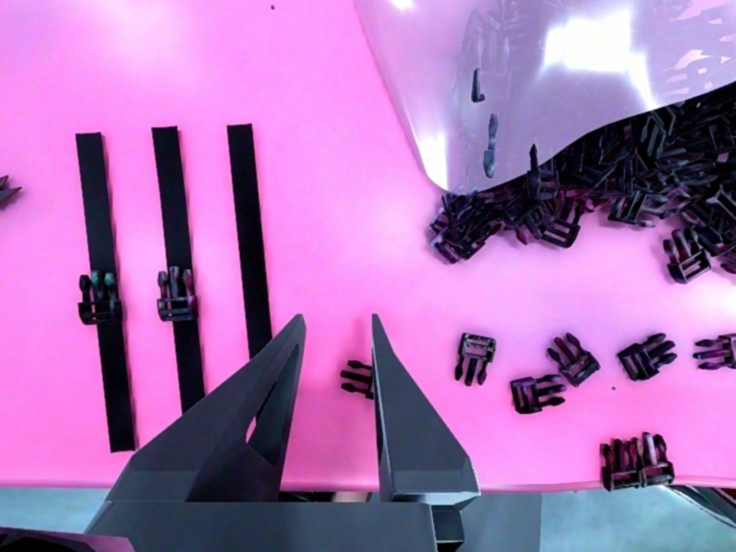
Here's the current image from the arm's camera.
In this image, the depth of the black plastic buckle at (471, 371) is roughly 16.0 centimeters.
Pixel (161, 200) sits 15.5 centimeters from the camera.
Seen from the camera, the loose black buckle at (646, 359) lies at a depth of 16.1 centimeters.
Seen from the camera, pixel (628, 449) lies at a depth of 16.3 centimeters.
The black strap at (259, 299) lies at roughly 15.8 centimeters from the camera.
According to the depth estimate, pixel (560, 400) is 16.0 centimeters from the camera.
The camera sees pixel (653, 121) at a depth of 13.4 centimeters.
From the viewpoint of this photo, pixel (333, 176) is 15.9 centimeters away.
